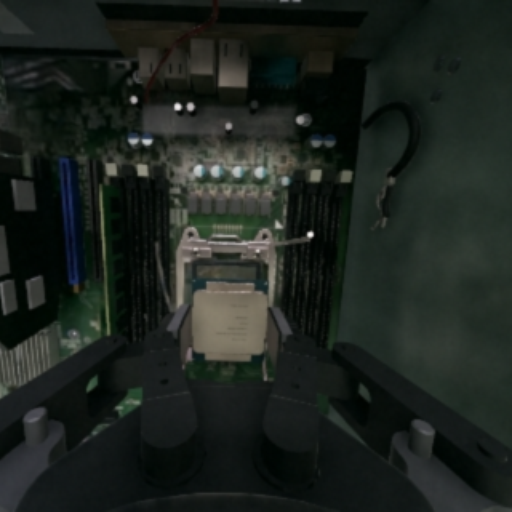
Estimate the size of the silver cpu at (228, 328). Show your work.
Real size ≈ 5.1 cm
Endpoints: (228, 361), (230, 278)
Size in the image = √((230 − 228)² + (361 − 278)²) = 83 px
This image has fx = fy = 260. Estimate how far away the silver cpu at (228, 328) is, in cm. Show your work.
Depth = focal length × real size ÷ size in the image = 260 × 5.1 ÷ 83 = 16.0 cm
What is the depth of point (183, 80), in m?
0.165
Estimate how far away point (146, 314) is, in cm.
19.9
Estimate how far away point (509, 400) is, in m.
0.085
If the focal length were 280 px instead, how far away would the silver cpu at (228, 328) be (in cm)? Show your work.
Depth = focal length × real size ÷ size in the image = 280 × 5.1 ÷ 83 = 17.2 cm
